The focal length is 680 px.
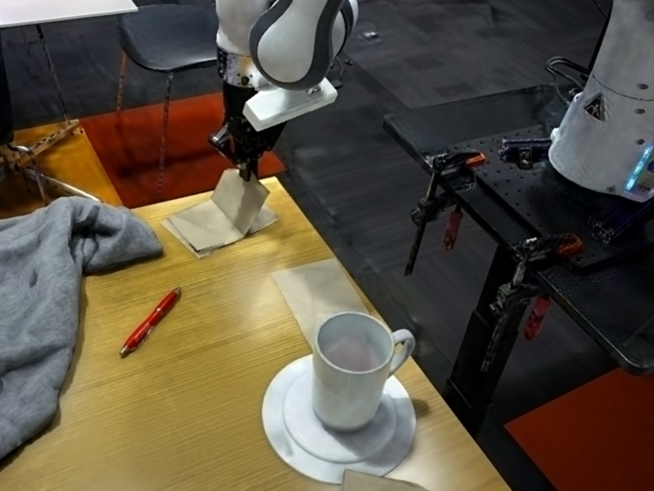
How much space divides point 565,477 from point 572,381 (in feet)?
1.030

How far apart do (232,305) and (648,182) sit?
62.1 cm

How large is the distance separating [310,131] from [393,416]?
6.650ft

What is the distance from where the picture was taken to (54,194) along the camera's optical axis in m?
2.302

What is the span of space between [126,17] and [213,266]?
1.605m

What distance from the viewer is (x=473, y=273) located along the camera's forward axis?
7.250 feet

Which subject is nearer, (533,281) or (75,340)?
(75,340)

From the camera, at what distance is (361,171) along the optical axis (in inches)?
101.39

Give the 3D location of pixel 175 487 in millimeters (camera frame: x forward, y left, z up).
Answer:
(752, 167, -266)

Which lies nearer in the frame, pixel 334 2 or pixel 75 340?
pixel 334 2

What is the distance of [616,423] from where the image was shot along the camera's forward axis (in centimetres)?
182.8

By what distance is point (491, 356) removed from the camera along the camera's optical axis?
102.2cm

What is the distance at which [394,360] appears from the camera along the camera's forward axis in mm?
829

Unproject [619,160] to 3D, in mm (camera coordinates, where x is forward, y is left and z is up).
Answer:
(944, -403, 118)

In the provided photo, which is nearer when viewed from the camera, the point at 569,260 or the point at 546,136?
the point at 569,260

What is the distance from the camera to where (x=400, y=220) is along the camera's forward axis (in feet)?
7.805

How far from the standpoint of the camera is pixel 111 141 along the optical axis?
2559 mm
